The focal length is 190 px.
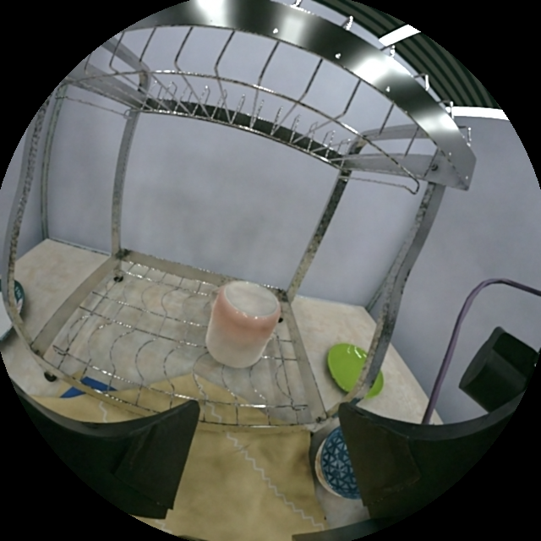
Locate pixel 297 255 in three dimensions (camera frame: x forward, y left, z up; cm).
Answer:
(54.6, -7.5, 4.2)

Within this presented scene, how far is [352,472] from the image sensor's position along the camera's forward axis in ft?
0.486

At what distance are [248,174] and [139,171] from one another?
272mm

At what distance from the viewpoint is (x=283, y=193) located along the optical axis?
0.453 m

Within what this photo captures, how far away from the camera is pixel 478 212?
12.78 inches

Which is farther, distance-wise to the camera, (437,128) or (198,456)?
(198,456)

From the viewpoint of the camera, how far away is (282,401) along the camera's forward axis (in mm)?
260

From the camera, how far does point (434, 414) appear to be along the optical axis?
26.6 cm

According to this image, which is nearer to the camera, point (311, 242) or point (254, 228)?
point (311, 242)

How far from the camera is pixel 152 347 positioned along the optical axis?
0.255 m

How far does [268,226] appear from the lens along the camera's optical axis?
48.8 cm

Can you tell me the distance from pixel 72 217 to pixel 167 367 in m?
0.534

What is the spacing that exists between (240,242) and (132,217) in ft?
0.987

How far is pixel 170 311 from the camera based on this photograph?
1.112ft

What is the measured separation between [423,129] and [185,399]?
335 mm

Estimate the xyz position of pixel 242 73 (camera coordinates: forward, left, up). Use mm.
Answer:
(281, 65, 454)

